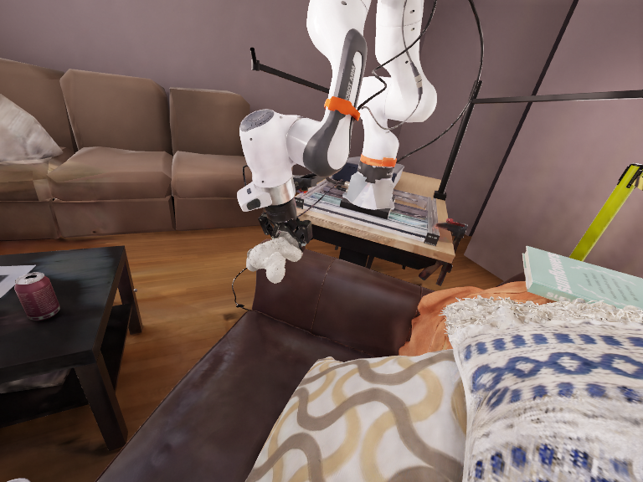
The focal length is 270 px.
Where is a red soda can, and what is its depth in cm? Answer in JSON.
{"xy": [26, 289], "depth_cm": 69.2}
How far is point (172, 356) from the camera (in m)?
1.208
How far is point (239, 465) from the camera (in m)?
0.492
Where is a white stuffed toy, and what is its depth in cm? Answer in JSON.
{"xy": [269, 255], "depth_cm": 63.5}
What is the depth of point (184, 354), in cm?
122.7
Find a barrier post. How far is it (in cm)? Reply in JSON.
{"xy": [607, 208], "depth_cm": 142.3}
